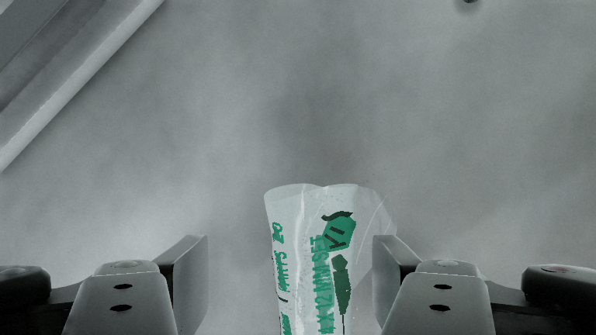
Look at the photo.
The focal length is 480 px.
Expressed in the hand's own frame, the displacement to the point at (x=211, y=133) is 2.6 centimetres to the left, 4.0 centimetres up and 1.9 centimetres forward.
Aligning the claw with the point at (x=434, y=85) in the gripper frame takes 4.5 centimetres to the right and 5.5 centimetres up.
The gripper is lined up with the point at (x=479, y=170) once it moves 6.0 centimetres to the right and 2.8 centimetres up.
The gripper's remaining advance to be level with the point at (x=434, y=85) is 1.5 centimetres.
